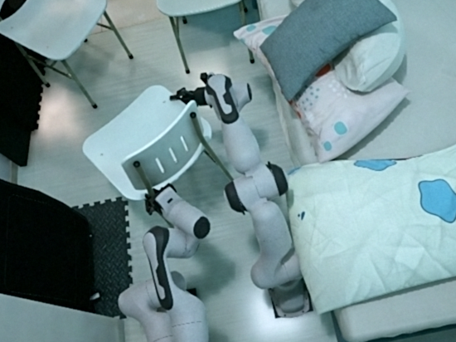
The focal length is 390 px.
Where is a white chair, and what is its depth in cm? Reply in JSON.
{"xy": [153, 159], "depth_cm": 123.9}
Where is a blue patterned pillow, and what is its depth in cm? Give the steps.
Location: (378, 223)
Edge pixels: (386, 159), (417, 284)
Span in pixels = sqrt((417 - 386)**2 + (284 - 159)**2) = 129 px
Real span ~ 42.6 cm
Distance = focal length * real span / span in pixels = 390 * 42.6 / 129 = 128.8 cm
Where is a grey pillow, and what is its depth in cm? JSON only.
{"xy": [292, 65], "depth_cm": 136.2}
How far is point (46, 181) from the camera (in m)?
2.083
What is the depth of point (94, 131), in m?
2.160
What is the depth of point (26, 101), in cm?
212.1
